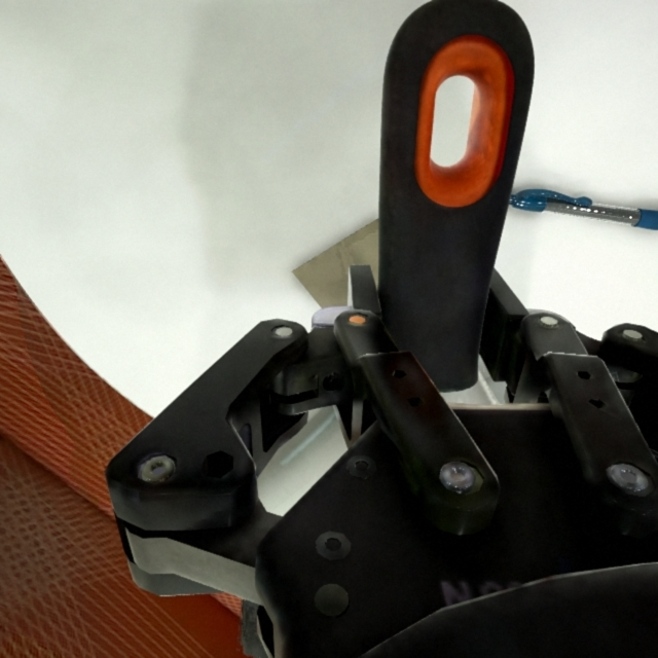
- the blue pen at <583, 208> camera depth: 301 mm
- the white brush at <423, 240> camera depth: 132 mm
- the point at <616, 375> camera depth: 120 mm
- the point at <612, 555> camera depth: 71 mm
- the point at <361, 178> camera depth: 301 mm
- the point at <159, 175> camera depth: 298 mm
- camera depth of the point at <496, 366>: 142 mm
